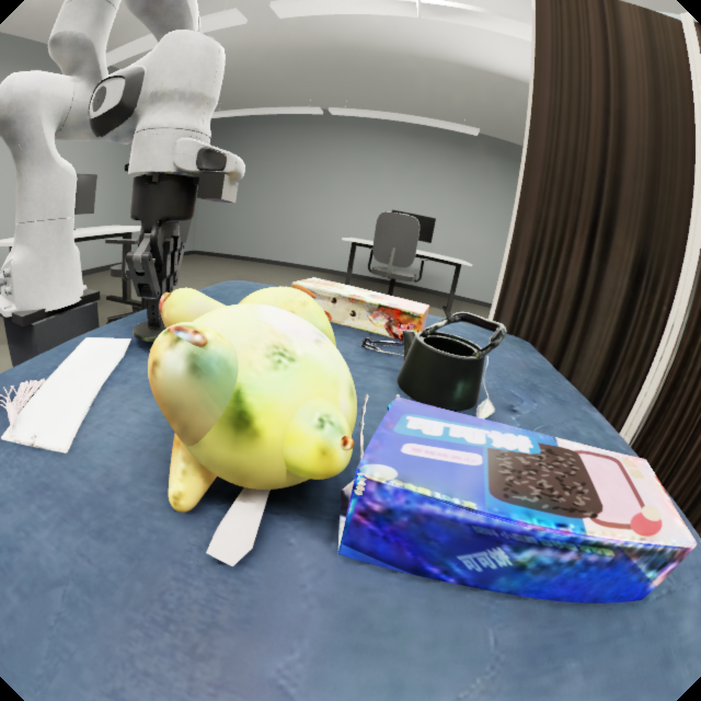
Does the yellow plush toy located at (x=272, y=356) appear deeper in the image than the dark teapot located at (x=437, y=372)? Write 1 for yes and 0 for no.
0
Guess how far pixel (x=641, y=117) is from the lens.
39.4 cm or so.
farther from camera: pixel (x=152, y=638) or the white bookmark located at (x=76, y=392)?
The white bookmark located at (x=76, y=392) is the more distant one.
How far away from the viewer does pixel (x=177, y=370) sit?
Its depth is about 12.0 cm.
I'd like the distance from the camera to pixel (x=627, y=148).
Maybe 44.3 cm.
